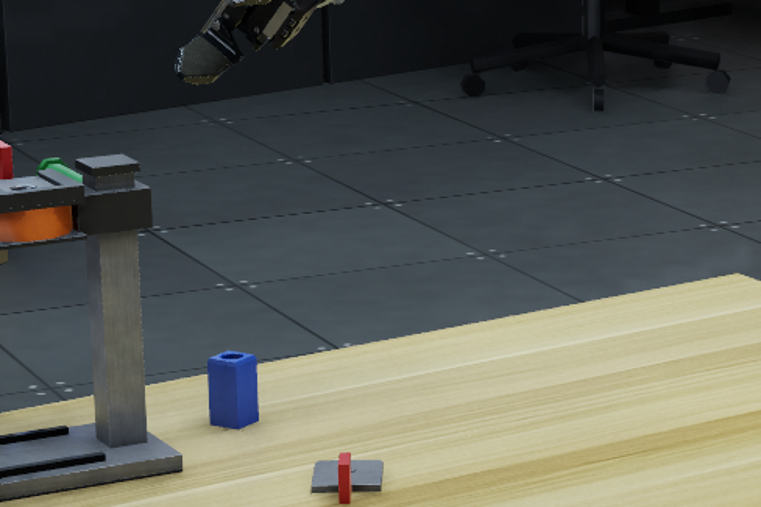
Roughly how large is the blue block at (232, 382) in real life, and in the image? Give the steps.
Actual size ~ 5.3 cm
Opposite edges: (231, 351), (234, 428)
Size in the image = sqrt((234 - 231)**2 + (428 - 351)**2) = 77 px
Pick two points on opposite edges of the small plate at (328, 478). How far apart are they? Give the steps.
Actual size ~ 4.6 cm
Opposite edges: (313, 475), (382, 481)
Size in the image = sqrt((382 - 313)**2 + (481 - 475)**2) = 69 px
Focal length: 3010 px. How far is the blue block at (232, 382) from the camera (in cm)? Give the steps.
Distance from the camera = focal length * actual size / size in the image = 3010 * 5.3 / 77 = 207.2 cm
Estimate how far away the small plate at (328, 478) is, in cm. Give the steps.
Distance from the camera = focal length * actual size / size in the image = 3010 * 4.6 / 69 = 200.7 cm
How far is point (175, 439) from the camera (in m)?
2.01
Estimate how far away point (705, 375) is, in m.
2.14
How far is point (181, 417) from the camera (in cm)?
205.6
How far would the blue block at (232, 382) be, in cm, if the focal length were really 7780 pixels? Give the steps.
Distance from the camera = focal length * actual size / size in the image = 7780 * 5.3 / 77 = 535.5 cm
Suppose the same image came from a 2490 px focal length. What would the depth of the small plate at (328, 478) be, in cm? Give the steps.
Distance from the camera = focal length * actual size / size in the image = 2490 * 4.6 / 69 = 166.0 cm
